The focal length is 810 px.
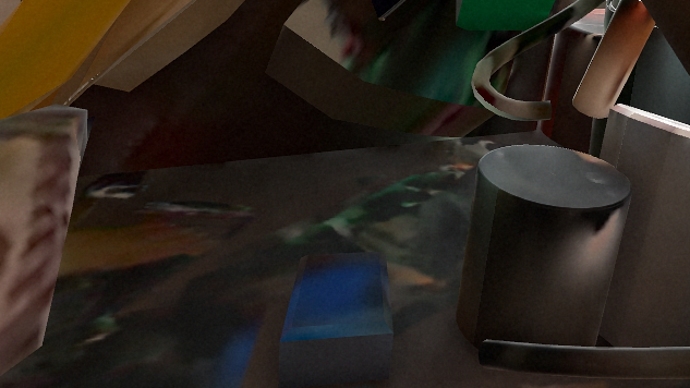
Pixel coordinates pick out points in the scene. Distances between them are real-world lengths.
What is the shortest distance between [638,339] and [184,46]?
21.9 centimetres

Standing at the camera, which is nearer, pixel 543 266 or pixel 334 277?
pixel 543 266

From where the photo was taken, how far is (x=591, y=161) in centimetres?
27.8

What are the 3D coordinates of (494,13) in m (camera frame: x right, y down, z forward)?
(0.069, -0.084, 0.377)

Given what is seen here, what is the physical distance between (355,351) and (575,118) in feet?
0.779

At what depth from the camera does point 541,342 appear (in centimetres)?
26.8

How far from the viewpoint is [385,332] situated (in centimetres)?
25.6

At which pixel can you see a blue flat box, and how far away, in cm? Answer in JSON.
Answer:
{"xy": [346, 294], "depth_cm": 27.1}

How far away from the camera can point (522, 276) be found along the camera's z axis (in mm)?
259

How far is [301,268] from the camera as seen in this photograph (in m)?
0.289

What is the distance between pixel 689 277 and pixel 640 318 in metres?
0.023

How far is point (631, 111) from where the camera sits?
26.8cm

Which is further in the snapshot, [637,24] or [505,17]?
[505,17]

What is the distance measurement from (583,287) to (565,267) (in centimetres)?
1.1

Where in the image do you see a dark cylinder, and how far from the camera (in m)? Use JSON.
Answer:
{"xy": [531, 240], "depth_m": 0.253}

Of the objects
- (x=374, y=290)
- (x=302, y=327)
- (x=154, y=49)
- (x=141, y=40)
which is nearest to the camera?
(x=302, y=327)

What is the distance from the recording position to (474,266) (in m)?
0.273

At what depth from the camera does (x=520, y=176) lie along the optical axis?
10.42 inches

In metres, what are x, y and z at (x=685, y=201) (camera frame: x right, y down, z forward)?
(0.107, 0.002, 0.256)
